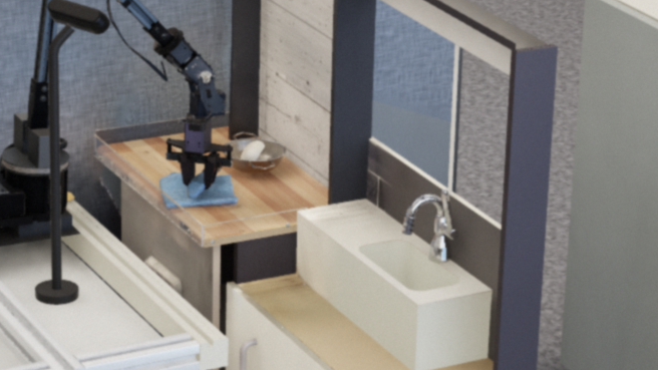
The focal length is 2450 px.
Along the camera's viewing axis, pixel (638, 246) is 3.96 m out.
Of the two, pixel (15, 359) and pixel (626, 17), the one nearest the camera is pixel (15, 359).
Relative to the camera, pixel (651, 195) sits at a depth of 3.90 m.
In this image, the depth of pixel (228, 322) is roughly 3.54 m.
